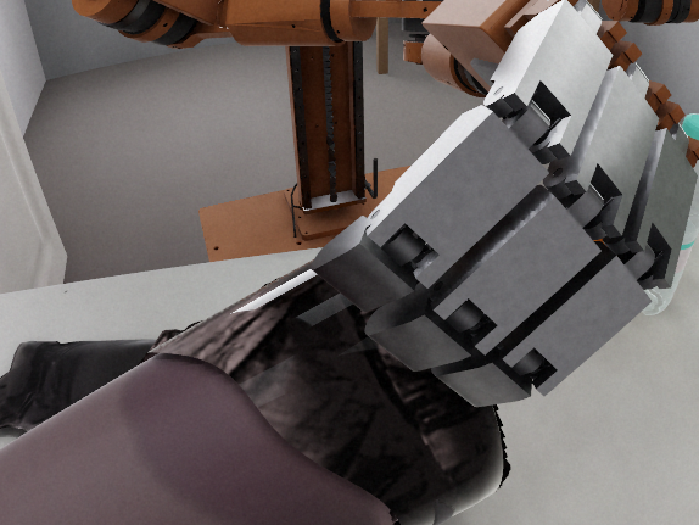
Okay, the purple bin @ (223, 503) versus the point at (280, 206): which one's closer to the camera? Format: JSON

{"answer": "purple bin @ (223, 503)"}

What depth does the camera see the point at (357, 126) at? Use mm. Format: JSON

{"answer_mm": 1262}

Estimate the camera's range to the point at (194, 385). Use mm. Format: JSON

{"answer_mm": 333}

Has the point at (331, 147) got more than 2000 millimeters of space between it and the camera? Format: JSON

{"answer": false}

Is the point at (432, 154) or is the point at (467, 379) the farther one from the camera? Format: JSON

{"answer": "point at (467, 379)"}

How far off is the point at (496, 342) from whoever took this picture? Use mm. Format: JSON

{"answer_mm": 243}

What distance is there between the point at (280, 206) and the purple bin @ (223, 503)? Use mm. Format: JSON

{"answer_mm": 1188}

